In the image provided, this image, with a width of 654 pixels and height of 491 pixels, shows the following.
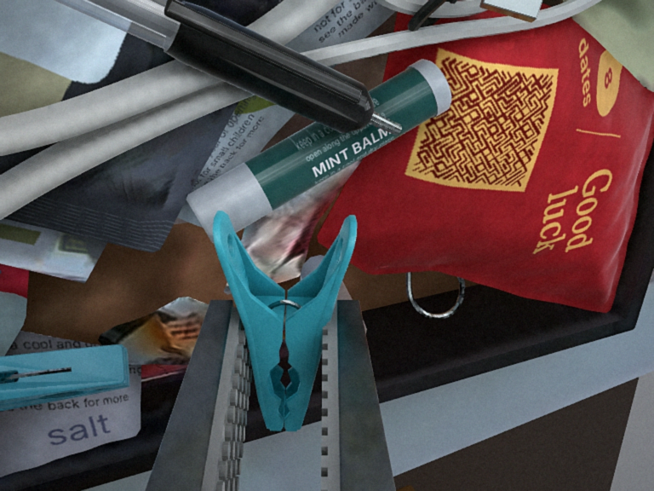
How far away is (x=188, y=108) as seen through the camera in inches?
5.85

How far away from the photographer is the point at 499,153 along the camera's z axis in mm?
197

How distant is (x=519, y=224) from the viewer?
0.212 metres

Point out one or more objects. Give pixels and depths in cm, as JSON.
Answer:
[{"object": "blue clothes peg", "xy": [26, 377], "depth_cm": 17.2}, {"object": "pen", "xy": [197, 37], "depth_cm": 13.6}]

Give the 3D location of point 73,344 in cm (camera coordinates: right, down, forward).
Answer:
(-7.6, 3.0, 20.6)

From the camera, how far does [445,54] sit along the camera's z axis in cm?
19.0

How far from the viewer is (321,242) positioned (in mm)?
211

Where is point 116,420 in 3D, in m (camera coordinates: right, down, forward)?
(-0.065, 0.054, 0.211)

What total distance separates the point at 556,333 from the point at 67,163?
205 mm

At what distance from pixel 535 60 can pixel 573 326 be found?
0.427 ft

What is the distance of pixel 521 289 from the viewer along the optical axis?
0.242 m

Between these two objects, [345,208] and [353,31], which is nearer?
[353,31]

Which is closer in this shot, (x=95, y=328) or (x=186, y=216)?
(x=186, y=216)

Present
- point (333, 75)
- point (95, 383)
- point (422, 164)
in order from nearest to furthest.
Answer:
1. point (333, 75)
2. point (95, 383)
3. point (422, 164)

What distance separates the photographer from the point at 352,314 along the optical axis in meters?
0.142

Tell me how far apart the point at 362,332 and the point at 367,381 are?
0.013 metres

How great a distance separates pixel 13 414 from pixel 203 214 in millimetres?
91

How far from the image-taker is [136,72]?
154mm
